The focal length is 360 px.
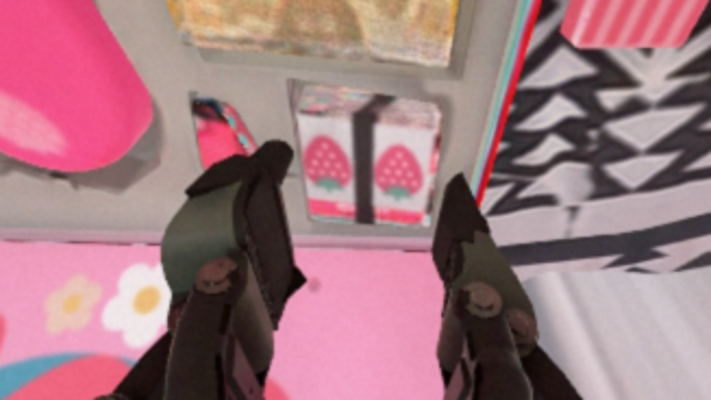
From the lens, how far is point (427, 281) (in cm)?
15.9

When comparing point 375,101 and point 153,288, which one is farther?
point 153,288

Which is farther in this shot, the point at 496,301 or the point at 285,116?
the point at 285,116

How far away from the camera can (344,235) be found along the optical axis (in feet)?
0.555

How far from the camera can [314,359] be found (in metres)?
0.149

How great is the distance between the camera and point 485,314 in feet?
0.261

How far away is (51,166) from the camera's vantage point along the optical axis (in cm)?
14.4

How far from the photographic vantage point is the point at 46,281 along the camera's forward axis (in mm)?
166

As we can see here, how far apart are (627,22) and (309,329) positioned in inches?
6.86

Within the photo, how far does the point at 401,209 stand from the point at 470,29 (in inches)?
3.00

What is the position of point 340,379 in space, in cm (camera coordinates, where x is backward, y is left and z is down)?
(-14.6, 0.6, 6.9)

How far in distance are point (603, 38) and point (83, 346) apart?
0.802ft

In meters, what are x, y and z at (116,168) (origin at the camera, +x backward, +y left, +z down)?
(-0.165, 0.110, -0.015)

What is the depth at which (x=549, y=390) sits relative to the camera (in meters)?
0.081

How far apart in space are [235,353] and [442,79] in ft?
0.307

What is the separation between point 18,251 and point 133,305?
0.068 meters

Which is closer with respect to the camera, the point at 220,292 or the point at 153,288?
the point at 220,292

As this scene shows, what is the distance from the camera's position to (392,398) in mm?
142

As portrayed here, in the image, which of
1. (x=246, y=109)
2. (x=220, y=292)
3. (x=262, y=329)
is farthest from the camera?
(x=246, y=109)

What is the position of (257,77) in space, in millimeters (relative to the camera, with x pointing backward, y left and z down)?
(-113, 32, -40)

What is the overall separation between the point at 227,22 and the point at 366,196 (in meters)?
0.081

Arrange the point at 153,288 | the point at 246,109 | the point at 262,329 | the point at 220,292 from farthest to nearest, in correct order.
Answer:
the point at 153,288 > the point at 246,109 > the point at 262,329 > the point at 220,292

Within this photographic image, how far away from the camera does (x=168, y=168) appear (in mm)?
144
